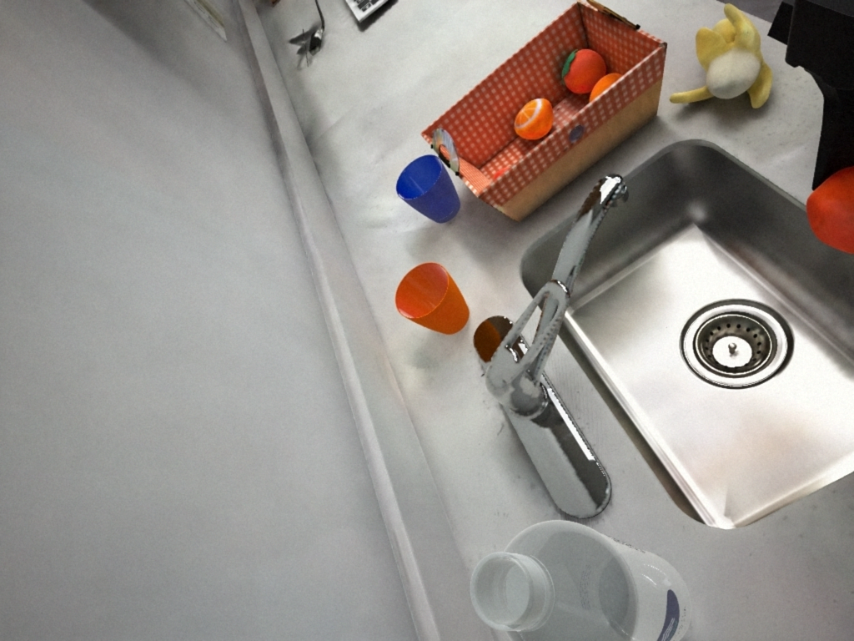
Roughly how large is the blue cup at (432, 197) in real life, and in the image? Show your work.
Actual size ≈ 10.0 cm
Opposite edges: (410, 163), (448, 221)
Apparent size = √((448 - 410)² + (221 - 163)²) = 69 px
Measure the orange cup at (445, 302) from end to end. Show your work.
Actual size ≈ 9.7 cm
Opposite edges: (401, 280), (469, 314)
Apparent size = √((469 - 401)² + (314 - 280)²) = 76 px
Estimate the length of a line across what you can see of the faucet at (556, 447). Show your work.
Actual size ≈ 12.1 cm
Opposite edges: (528, 401), (597, 514)
Apparent size = √((597 - 528)² + (514 - 401)²) = 132 px
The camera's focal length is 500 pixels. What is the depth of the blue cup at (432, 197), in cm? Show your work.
Distance = focal length · actual size / apparent size = 500 · 10.0 / 69 = 72.5 cm
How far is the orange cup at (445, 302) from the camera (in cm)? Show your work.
Distance = focal length · actual size / apparent size = 500 · 9.7 / 76 = 63.8 cm
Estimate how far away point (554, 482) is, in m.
0.489
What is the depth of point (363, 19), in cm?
117.0
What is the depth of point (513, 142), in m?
0.738
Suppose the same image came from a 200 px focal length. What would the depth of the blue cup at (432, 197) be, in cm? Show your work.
Distance = focal length · actual size / apparent size = 200 · 10.0 / 69 = 29.0 cm
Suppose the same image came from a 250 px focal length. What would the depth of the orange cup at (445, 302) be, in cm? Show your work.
Distance = focal length · actual size / apparent size = 250 · 9.7 / 76 = 31.9 cm
